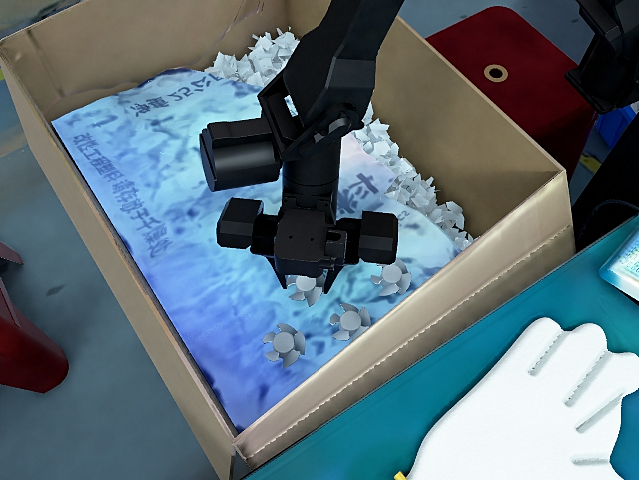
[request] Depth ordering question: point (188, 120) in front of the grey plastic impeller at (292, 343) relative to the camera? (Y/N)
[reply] N
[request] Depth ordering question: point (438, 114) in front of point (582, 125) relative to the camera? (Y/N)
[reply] Y
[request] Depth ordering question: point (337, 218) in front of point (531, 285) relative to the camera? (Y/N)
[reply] N
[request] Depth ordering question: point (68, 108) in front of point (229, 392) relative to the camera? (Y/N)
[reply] N
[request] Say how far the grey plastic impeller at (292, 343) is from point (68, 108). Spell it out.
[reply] Four hundred forty-four millimetres
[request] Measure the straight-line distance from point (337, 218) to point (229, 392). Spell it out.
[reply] Two hundred forty-two millimetres
